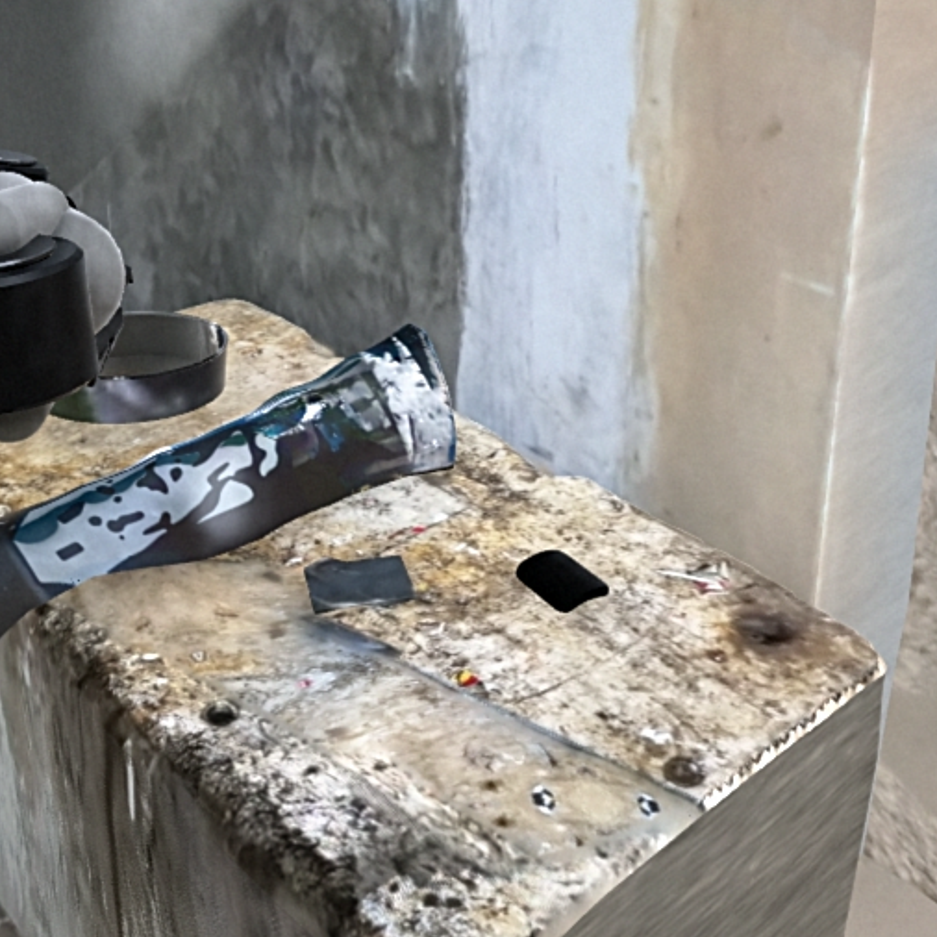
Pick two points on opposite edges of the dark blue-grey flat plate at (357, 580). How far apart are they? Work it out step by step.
True size ≈ 7.2 cm
Opposite edges: (307, 587), (409, 574)
Apparent size = √((409 - 307)² + (587 - 574)²) = 103 px
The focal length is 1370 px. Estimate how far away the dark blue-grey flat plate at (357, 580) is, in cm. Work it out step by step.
Depth = focal length · true size / apparent size = 1370 · 7.2 / 103 = 95.8 cm
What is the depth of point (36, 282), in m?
0.604
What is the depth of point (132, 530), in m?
0.959
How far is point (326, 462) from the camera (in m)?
1.057
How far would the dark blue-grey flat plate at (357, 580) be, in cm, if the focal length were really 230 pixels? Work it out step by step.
Depth = focal length · true size / apparent size = 230 · 7.2 / 103 = 16.1 cm
